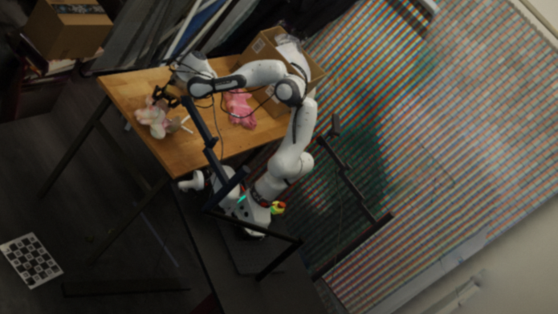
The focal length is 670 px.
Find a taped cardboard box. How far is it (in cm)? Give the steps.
Position in the image: (53, 34)
Opposite edges: (23, 27), (113, 27)
Size in pixels = 113 - 23 = 90 px
True size ≈ 45.4 cm
Distance = focal length × true size / size in pixels = 670 × 45.4 / 90 = 338.0 cm
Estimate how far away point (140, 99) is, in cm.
311.3
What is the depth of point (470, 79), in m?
3.57
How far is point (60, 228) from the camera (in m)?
3.49
